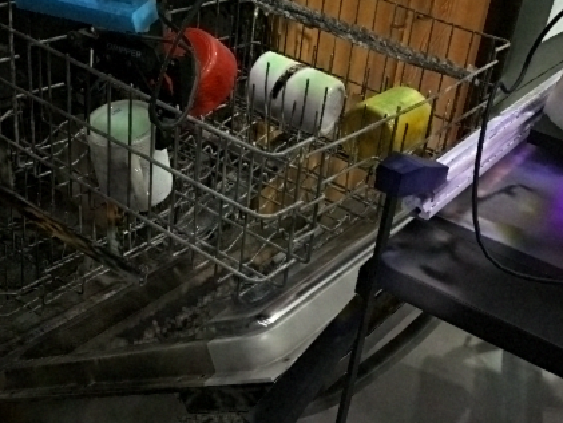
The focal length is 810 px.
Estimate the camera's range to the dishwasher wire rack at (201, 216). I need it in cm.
95.9 cm
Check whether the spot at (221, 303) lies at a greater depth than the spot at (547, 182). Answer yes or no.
yes
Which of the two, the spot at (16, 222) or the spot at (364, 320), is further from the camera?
the spot at (16, 222)
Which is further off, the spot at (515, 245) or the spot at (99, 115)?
the spot at (99, 115)
